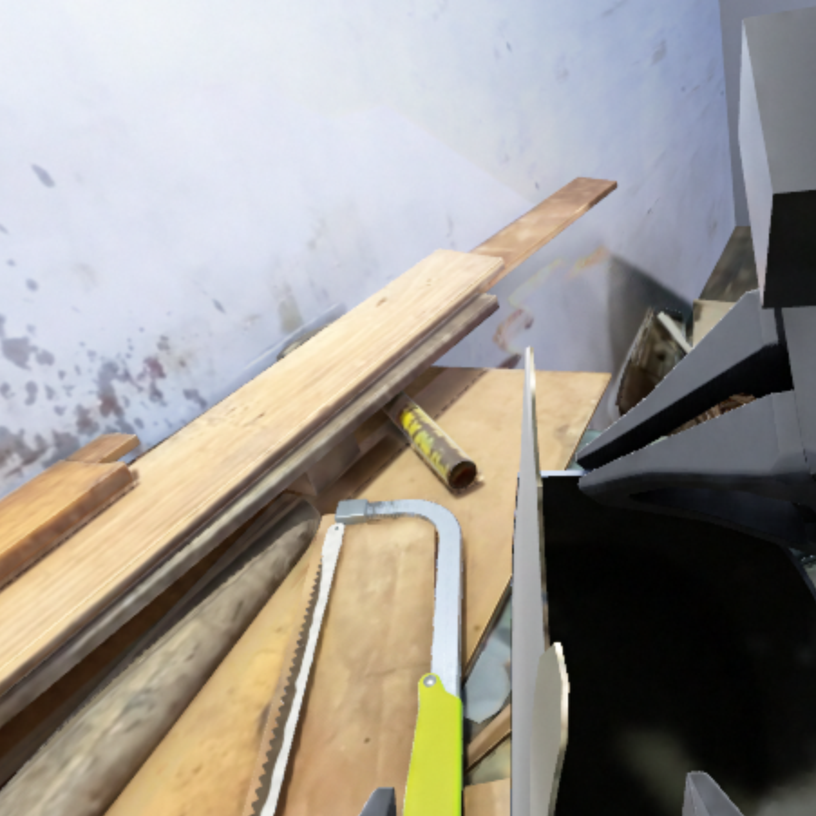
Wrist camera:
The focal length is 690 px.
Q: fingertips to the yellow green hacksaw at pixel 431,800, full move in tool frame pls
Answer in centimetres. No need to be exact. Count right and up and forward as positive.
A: -4, -19, 15
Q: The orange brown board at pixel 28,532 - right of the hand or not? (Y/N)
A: N
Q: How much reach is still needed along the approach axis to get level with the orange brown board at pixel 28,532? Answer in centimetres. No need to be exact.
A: 28
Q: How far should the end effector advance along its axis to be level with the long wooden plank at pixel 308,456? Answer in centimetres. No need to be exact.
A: 38
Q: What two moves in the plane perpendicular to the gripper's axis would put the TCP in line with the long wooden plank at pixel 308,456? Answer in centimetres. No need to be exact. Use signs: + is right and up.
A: -15, -13
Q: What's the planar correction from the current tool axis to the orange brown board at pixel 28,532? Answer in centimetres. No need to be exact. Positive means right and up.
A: -30, -13
